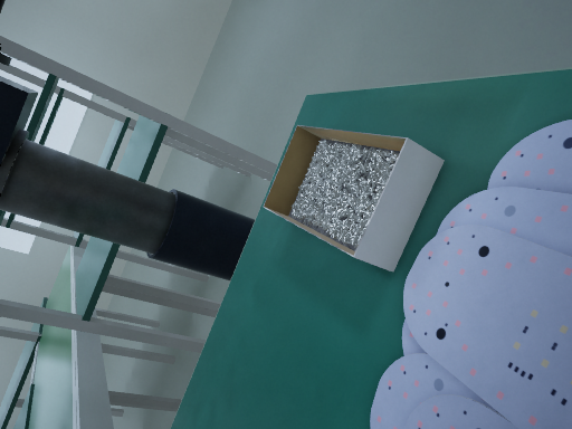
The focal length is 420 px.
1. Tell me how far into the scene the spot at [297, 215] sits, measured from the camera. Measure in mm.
Approximately 462 millimetres.
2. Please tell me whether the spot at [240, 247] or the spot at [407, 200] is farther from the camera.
The spot at [240, 247] lies farther out.
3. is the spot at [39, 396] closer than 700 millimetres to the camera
No.
